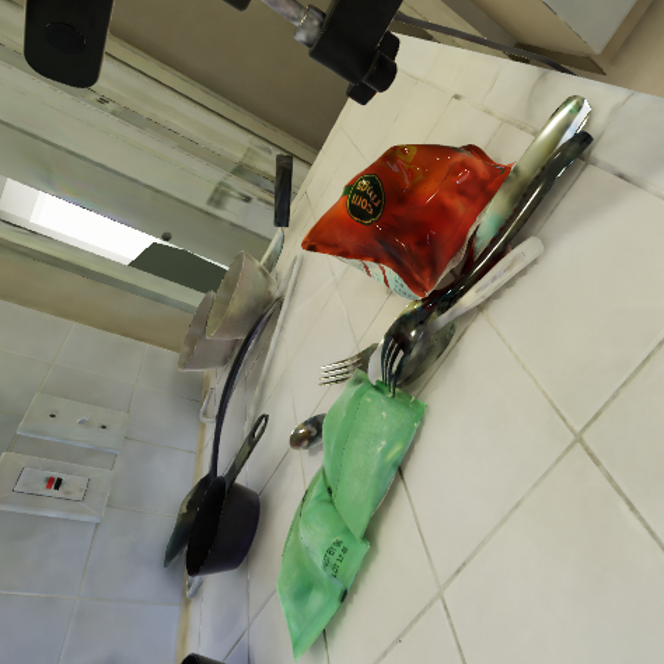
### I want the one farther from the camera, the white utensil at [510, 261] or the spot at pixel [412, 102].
The spot at pixel [412, 102]

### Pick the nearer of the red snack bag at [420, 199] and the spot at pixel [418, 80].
The red snack bag at [420, 199]

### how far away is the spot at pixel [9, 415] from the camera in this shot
70 centimetres

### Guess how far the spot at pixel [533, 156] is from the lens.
28 centimetres

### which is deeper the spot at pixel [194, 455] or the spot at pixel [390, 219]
The spot at pixel [194, 455]

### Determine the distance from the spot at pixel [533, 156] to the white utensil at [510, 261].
7 centimetres

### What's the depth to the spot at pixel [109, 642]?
54 centimetres

